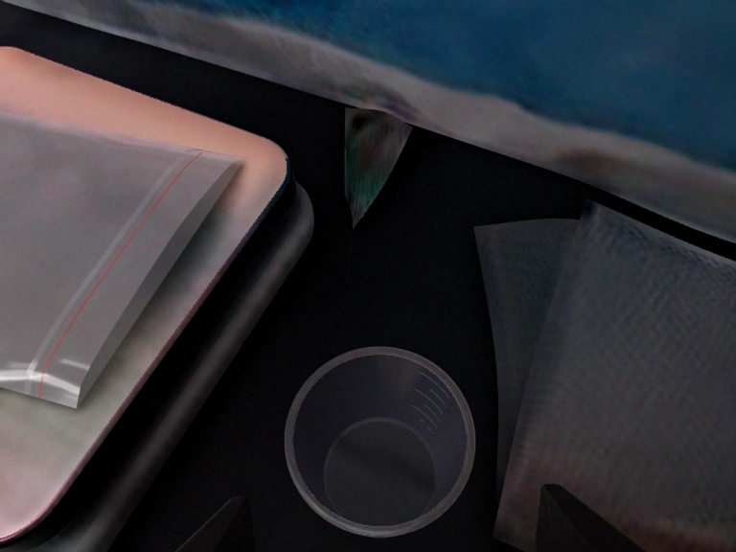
The depth of the dark triangular scrap seen at x=375, y=149 is 0.20 m.
The depth at the small clear measuring cup seen at x=347, y=432 is 0.16 m.
Between pixel x=145, y=30 and pixel x=580, y=345, the greater distance from the camera belongs to pixel x=145, y=30.
The distance from the small clear measuring cup seen at x=347, y=432 to the dark triangular scrap seen at x=375, y=149 is 0.10 m.
From the viewpoint of this photo, pixel x=652, y=498 is 0.14 m away.
When pixel x=29, y=435 and pixel x=213, y=232 are compared by distance to the camera, the closer is pixel x=29, y=435.
In this image, the depth of pixel x=725, y=505 is roughly 0.14 m.
From the viewpoint of this photo, pixel x=182, y=526 is 0.15 m away.
